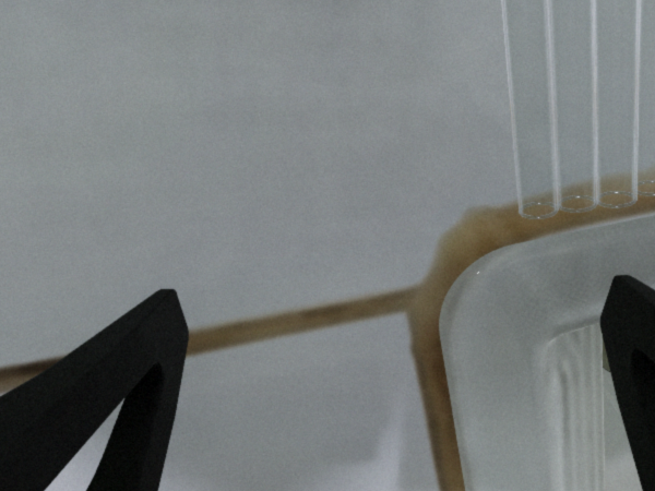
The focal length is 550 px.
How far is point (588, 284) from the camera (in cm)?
17.9
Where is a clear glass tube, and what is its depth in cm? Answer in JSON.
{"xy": [534, 156], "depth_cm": 15.1}
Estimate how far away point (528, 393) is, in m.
0.195
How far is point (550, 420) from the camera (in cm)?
20.6
